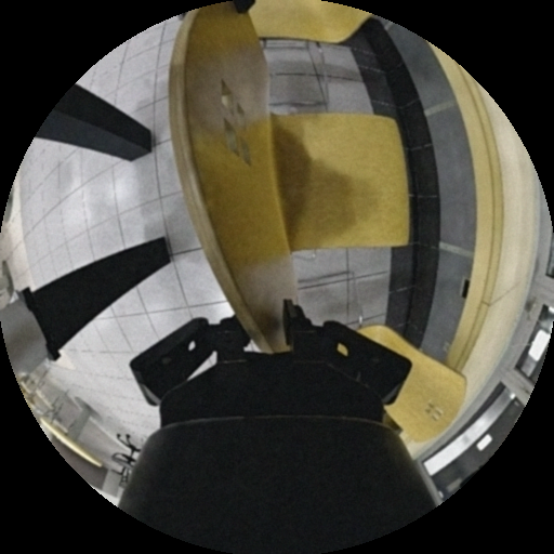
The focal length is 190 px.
Question: How far is pixel (133,351) from where the picture was taken (m)?
Answer: 1.052 meters

Question: How far is the wooden chair at (243,221) from me, looking through this camera (m)?
Answer: 0.118 meters

Question: Depth to pixel (200,154), please. (Unit: m)
Answer: 0.065 meters

Question: I'm checking: pixel (371,321) further than 0.6 meters from the camera?
Answer: yes

Question: How distant is the wooden chair at (243,221) from pixel (371,321) (m)?
Answer: 1.252 meters

